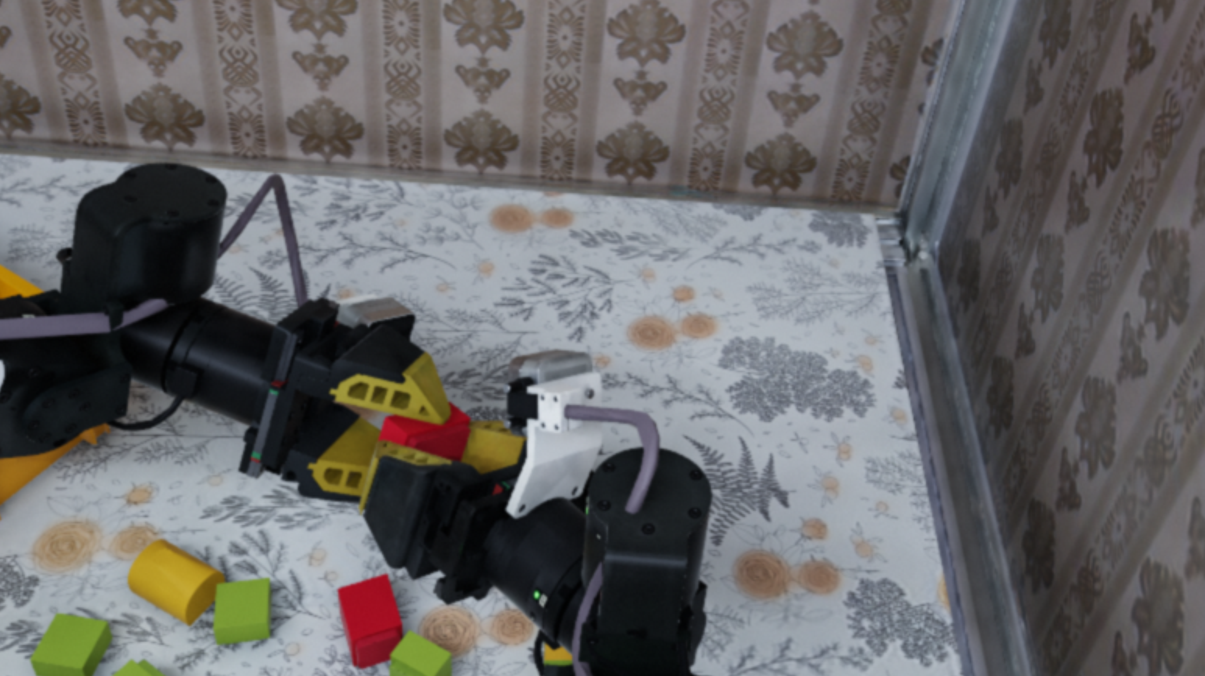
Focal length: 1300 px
Operator: What's the overall length of the yellow-orange toy block seen at column 192, row 595?
A: 0.056m B: 0.014m C: 0.028m
Robot: A
Operator: Depth reading at the yellow-orange toy block seen at column 192, row 595?
A: 1.316m B: 0.813m
Robot: B
